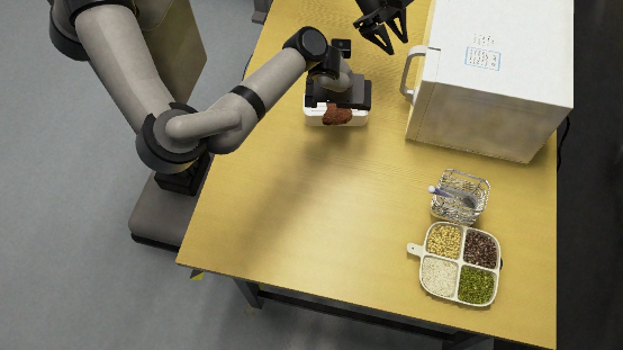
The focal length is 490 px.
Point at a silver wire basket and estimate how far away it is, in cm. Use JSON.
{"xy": [466, 221], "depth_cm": 105.3}
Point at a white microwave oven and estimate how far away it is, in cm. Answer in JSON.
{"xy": [469, 53], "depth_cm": 98.3}
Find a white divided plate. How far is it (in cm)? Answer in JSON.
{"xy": [465, 230], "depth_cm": 105.6}
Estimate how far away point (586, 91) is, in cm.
140.2
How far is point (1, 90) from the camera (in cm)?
205.7
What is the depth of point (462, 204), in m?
1.09
